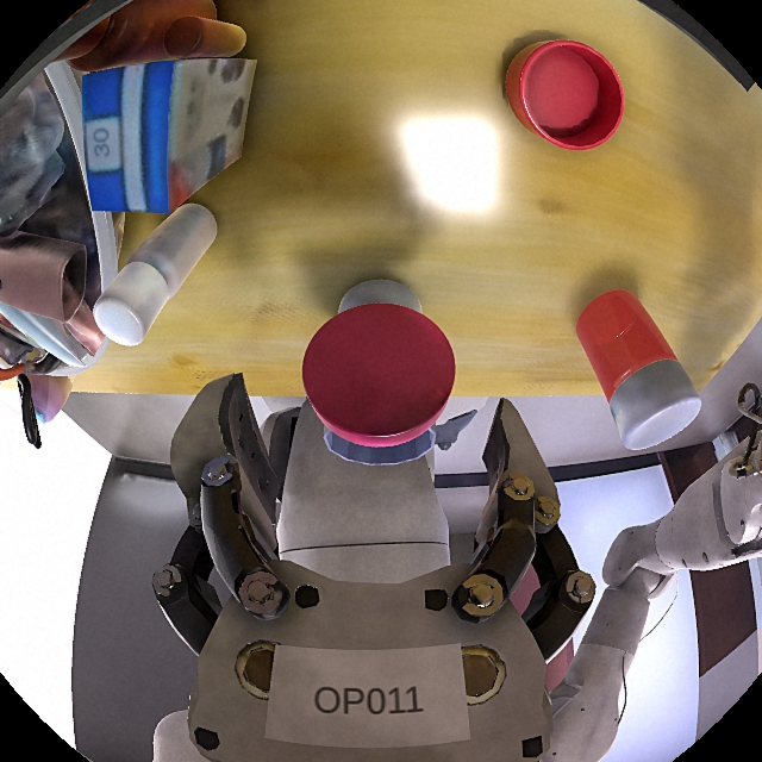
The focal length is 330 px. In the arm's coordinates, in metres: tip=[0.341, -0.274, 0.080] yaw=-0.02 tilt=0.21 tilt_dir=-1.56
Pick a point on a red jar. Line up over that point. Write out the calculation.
Red jar: pixel (623, 344)
Where the gripper would land: (377, 375)
Error right in the picture ≈ 0.150 m
Error up in the picture ≈ -0.011 m (measured in the arm's xy plane; from this camera angle, the point appears above the landing spot)
Picture right, in the arm's axes = (cos(yaw), sin(yaw)) = (cos(-0.02), sin(-0.02)) = (1.000, -0.020)
Picture up, in the arm's axes = (-sin(yaw), cos(yaw)) = (0.020, 1.000)
Move = error right * picture right + error up * picture up = 0.150 * (1.000, -0.020) + (-0.011) * (0.020, 1.000) = (0.150, -0.014) m
New position = tip + move = (0.341, -0.274) + (0.150, -0.014) = (0.491, -0.288) m
Distance to move = sqrt(0.150^2 + (-0.014)^2) = 0.151 m
Lined up to begin with (within 0.02 m)? 0.151 >= 0.02, so no
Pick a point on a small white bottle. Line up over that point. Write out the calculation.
Small white bottle: pixel (195, 220)
Where the gripper would land: (377, 375)
Error right in the picture ≈ -0.091 m
Error up in the picture ≈ 0.050 m
Picture right, in the arm's axes = (cos(yaw), sin(yaw)) = (cos(-0.02), sin(-0.02)) = (1.000, -0.020)
Picture up, in the arm's axes = (-sin(yaw), cos(yaw)) = (0.020, 1.000)
Move = error right * picture right + error up * picture up = -0.091 * (1.000, -0.020) + 0.050 * (0.020, 1.000) = (-0.090, 0.052) m
New position = tip + move = (0.341, -0.274) + (-0.090, 0.052) = (0.251, -0.222) m
Distance to move = sqrt((-0.090)^2 + 0.052^2) = 0.104 m
Lined up to begin with (within 0.02 m)? 0.104 >= 0.02, so no
